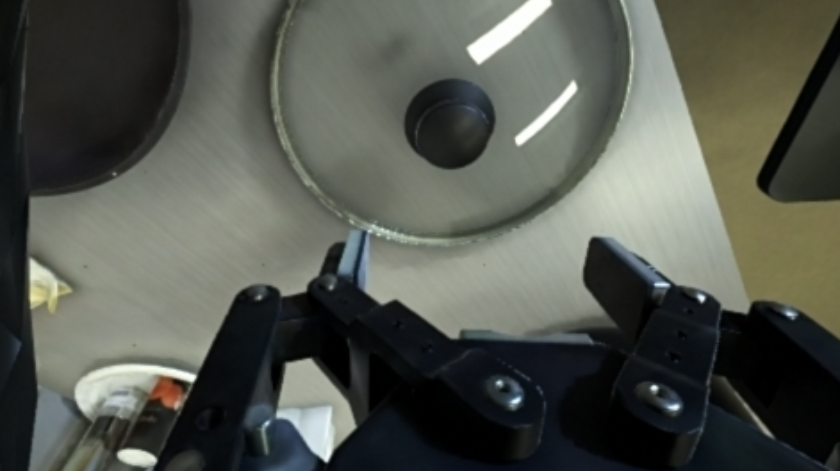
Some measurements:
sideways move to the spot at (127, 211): left 0.275 m
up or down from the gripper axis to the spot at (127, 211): down
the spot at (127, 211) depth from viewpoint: 0.351 m
